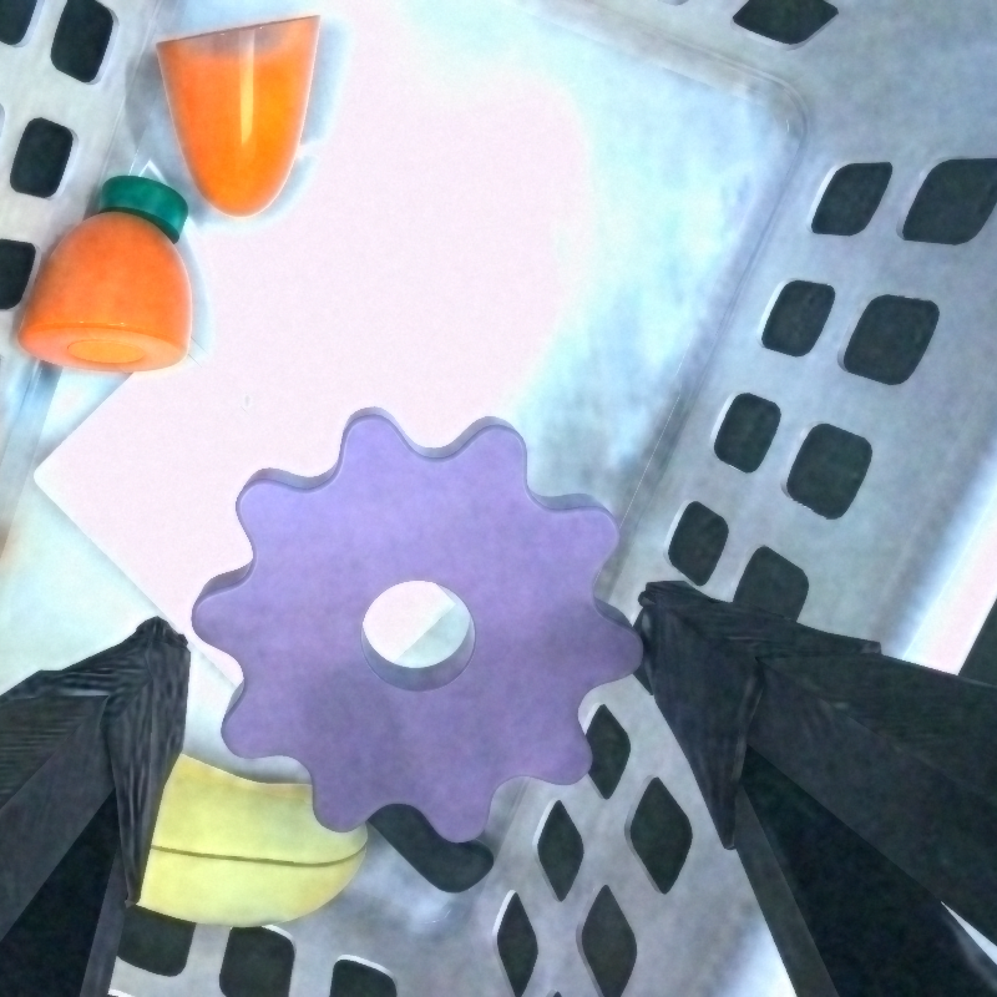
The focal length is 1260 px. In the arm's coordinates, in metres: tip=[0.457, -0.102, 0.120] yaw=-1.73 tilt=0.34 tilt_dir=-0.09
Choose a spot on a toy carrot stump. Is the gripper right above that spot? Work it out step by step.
Toy carrot stump: at (126, 310)
Spot straight below the gripper: (403, 448)
Error right in the picture: about -0.056 m
Error up in the picture: about 0.037 m
Picture right, in the arm's axes = (cos(yaw), sin(yaw)) = (cos(-1.73), sin(-1.73)) = (-0.159, -0.987)
Picture up, in the arm's axes = (-sin(yaw), cos(yaw)) = (0.987, -0.159)
Move = error right * picture right + error up * picture up = -0.056 * (-0.159, -0.987) + 0.037 * (0.987, -0.159) = (0.045, 0.049) m
Target = tip + move = (0.457, -0.102) + (0.045, 0.049) = (0.502, -0.053) m
Length of the move = sqrt(0.045^2 + 0.049^2) = 0.067 m
Lined up (within 0.02 m)? 0.067 >= 0.02, so no
